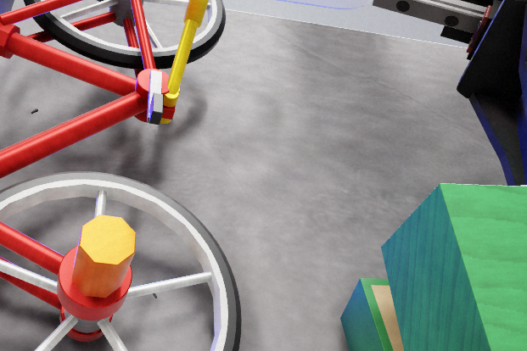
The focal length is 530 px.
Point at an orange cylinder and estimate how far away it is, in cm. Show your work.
Pixel: (104, 271)
Edge pixels: (76, 250), (130, 262)
Apparent size = sqrt((130 - 76)^2 + (262 - 250)^2) = 55 px
Real size: about 1.4 cm
Distance from the camera = focal length * real size / apparent size = 530 * 1.4 / 55 = 13.5 cm
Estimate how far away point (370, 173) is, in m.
0.252
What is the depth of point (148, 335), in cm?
17.8
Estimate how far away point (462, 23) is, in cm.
21.9
